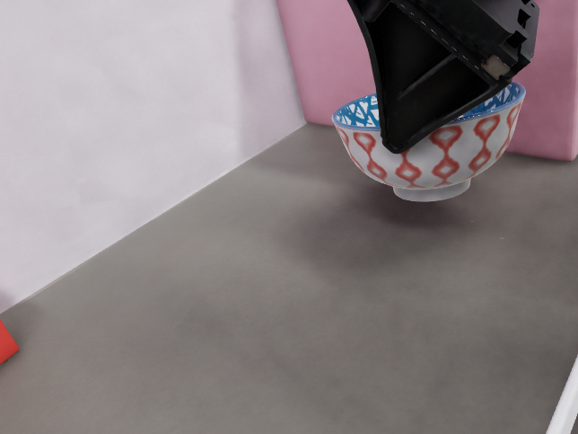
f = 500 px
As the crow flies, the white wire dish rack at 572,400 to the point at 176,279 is 30 cm.
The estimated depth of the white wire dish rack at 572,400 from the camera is 9 cm.
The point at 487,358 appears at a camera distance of 25 cm.
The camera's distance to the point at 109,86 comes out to 41 cm.
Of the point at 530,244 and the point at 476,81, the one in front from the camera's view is the point at 476,81.
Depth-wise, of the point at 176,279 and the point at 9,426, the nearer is the point at 9,426.
